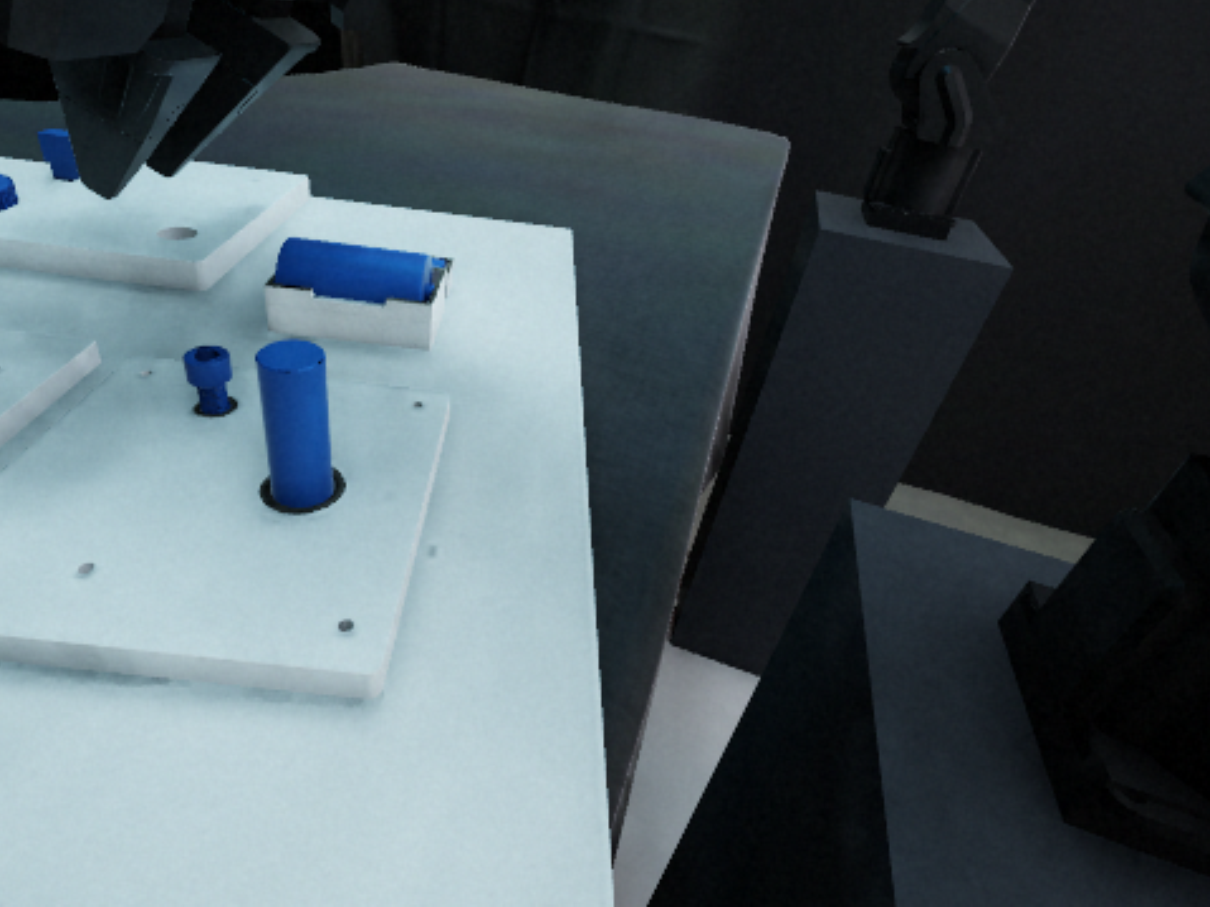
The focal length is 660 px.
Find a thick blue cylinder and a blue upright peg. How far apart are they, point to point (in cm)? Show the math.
Thick blue cylinder: at (304, 258), depth ≈ 26.2 cm
Blue upright peg: at (296, 413), depth ≈ 15.9 cm
Gap in the image plane ≈ 6.7 cm
Depth gap = 26.2 − 15.9 = 10.3 cm
Distance = √(gap in the image plane² + depth gap²) = √(6.7² + 10.3²) = 12.3 cm
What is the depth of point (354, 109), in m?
0.701
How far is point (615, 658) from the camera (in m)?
0.165
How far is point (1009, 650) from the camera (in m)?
0.182
